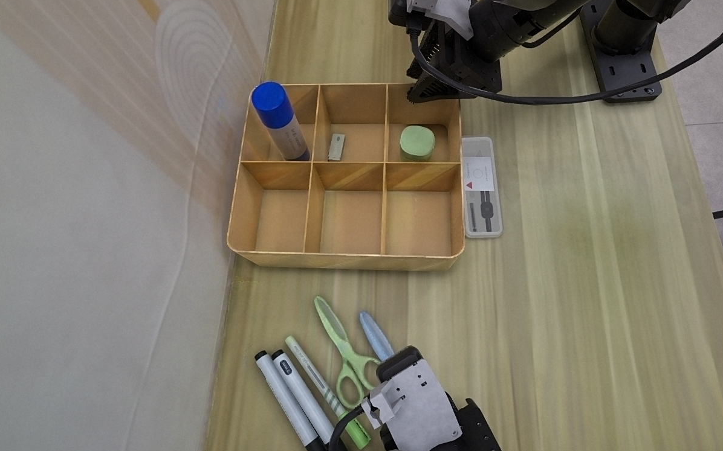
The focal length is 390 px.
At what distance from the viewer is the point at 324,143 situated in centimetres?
50.2

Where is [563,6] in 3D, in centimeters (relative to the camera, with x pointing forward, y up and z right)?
(32.4, 18.3, 16.8)

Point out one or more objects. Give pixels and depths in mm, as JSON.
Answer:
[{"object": "blue scissors", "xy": [367, 322], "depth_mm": 450}, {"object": "green scissors", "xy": [356, 362], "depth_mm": 434}, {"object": "glue bottle", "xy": [291, 134], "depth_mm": 452}, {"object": "green highlighter pen", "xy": [337, 404], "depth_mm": 419}, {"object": "black white marker", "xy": [283, 360], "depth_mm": 435}]

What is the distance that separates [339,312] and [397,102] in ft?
0.892

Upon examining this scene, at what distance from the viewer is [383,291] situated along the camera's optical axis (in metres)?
0.467

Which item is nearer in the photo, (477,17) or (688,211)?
(477,17)

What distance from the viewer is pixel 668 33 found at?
1433 millimetres

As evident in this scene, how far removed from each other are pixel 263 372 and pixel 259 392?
0.028 m

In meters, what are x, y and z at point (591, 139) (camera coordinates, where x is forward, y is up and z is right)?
(0.510, 0.113, 0.302)

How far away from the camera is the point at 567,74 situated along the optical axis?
1.791 feet

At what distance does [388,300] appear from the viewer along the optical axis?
1.517 feet

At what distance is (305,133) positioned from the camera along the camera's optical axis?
547 mm

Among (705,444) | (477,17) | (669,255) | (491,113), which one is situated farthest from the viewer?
(491,113)

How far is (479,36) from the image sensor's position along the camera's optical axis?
366 millimetres

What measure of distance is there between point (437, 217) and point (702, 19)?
1.685 metres

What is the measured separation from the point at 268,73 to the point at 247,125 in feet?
0.553

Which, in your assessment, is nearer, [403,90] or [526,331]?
[526,331]

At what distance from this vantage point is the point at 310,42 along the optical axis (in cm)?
60.5
